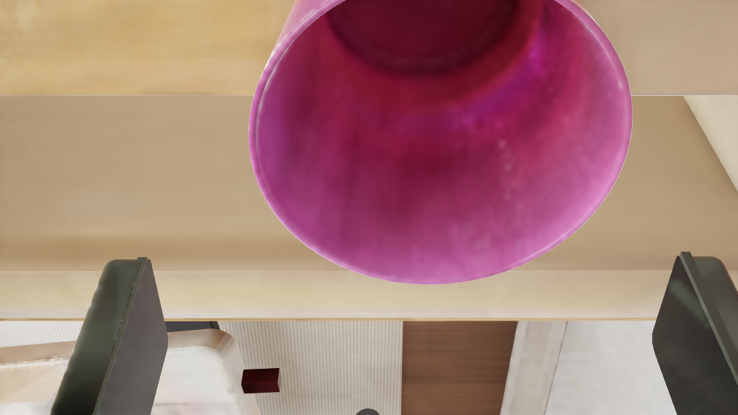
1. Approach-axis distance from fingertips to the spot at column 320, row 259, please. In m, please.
0.175
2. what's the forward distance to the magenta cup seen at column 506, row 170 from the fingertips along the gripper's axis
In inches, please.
2.0
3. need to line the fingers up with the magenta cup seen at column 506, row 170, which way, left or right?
right
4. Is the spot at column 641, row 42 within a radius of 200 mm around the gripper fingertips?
Yes
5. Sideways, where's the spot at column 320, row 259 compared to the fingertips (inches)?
1.2 to the left
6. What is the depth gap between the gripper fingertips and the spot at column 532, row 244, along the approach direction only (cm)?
2.5
